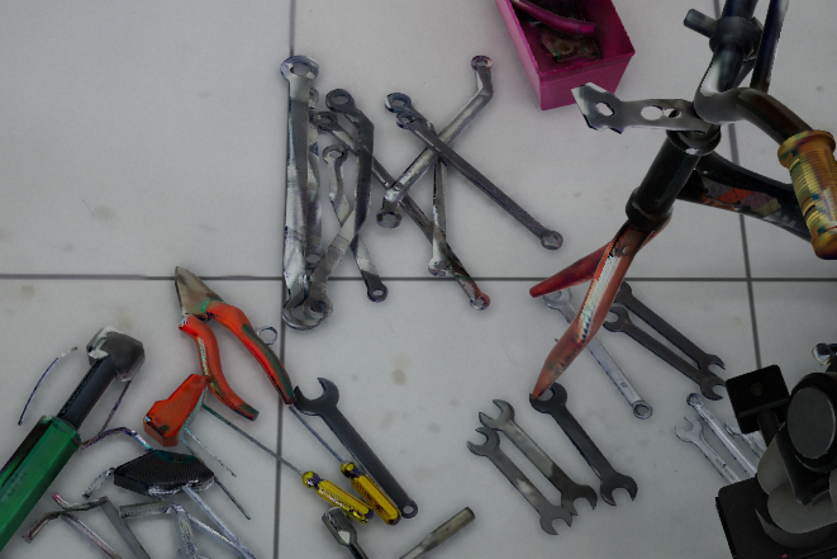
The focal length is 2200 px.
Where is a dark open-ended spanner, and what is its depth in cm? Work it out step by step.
Position in the image: (690, 370)
Edges: (617, 320), (713, 386)
Apparent size = √((713 - 617)² + (386 - 320)²) = 116 px
Real size ≈ 10.3 cm
Depth = focal length · real size / apparent size = 2200 · 10.3 / 116 = 195.3 cm
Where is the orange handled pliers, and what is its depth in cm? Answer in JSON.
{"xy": [201, 311], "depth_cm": 194.7}
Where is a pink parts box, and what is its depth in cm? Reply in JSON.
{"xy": [598, 6], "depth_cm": 210.6}
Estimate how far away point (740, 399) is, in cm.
160.0
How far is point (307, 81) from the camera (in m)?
2.098
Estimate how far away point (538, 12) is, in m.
2.112
